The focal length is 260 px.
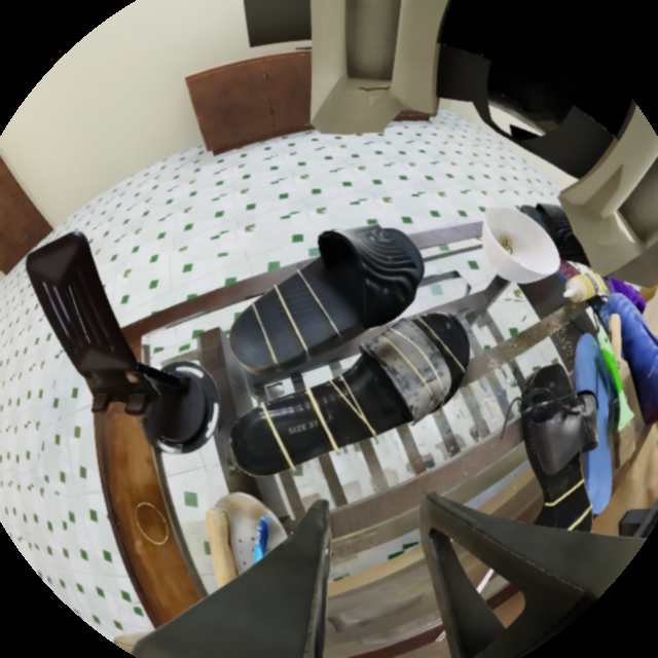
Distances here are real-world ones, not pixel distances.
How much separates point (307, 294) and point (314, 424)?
12.0 centimetres

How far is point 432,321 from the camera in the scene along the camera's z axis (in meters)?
0.255

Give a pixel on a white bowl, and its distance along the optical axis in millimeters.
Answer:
(529, 263), 284 millimeters

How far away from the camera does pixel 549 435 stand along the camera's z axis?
0.167m

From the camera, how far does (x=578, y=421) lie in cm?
15.5

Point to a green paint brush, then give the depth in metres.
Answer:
(615, 392), 0.194 metres

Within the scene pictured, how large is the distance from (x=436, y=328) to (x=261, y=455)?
0.656 feet

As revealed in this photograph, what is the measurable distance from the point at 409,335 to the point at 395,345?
18mm

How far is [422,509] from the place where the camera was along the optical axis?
7.2 cm

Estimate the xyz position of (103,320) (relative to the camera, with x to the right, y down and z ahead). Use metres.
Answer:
(-0.133, -0.005, 0.115)

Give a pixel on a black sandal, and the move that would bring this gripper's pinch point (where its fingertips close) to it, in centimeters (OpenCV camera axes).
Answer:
(439, 344), offset (9.3, -4.8, 16.8)

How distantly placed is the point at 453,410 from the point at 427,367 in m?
0.061

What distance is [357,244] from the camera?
0.730ft

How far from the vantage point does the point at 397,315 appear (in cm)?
25.0

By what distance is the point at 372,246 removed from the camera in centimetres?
24.1

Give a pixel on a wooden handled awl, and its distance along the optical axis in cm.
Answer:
(223, 536), 15.7 cm

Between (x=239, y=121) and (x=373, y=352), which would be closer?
(x=373, y=352)

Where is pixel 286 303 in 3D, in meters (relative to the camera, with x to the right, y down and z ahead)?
(-0.040, -0.024, 0.243)

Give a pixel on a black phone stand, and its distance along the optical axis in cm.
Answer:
[181,419], 21.2 cm

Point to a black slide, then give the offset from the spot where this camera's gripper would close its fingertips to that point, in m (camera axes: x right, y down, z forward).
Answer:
[344,308], offset (-0.001, -0.082, 0.166)

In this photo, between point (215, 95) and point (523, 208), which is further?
point (215, 95)

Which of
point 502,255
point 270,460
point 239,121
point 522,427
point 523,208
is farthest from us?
point 239,121

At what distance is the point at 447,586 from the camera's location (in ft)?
0.144
